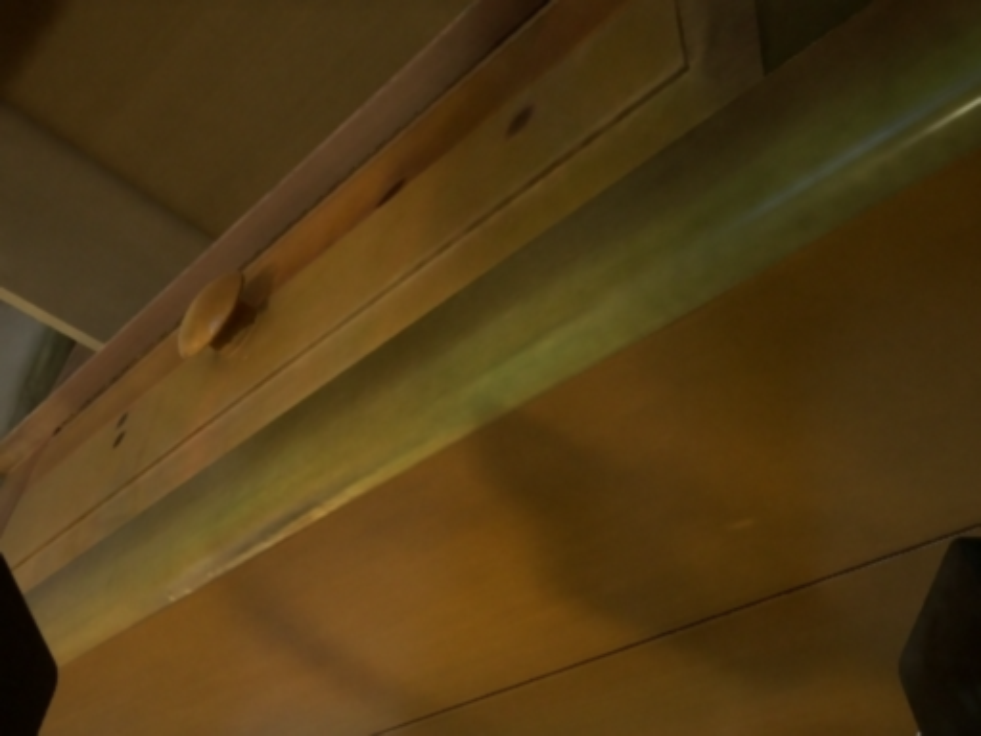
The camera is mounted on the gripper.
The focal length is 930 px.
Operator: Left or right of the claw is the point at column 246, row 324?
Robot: left
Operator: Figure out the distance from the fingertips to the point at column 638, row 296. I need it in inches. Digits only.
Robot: 2.2
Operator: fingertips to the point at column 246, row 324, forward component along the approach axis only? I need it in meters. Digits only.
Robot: 0.265
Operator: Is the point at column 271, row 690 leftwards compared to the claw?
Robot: yes
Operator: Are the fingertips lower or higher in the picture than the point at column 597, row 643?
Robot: higher
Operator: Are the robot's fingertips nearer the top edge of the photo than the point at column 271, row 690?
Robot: yes
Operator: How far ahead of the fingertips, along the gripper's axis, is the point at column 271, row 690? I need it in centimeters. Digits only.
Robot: 7.4
